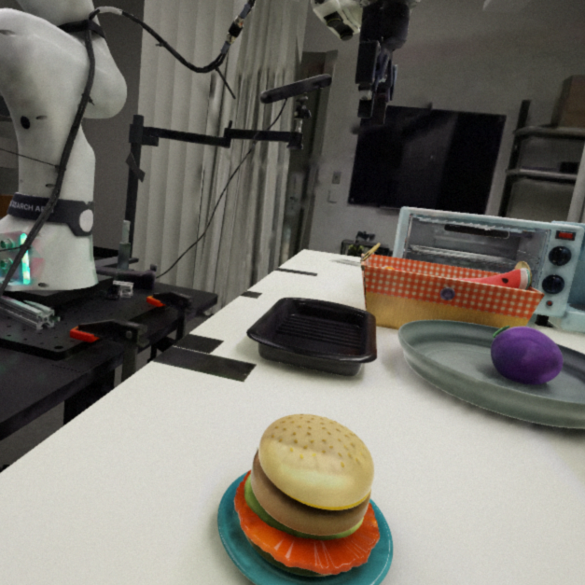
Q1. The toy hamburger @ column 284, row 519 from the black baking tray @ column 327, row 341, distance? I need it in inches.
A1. That's roughly 14.6 in.

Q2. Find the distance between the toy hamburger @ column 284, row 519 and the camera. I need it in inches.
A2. Estimated at 8.3 in.

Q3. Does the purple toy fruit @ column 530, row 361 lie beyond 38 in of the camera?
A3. No

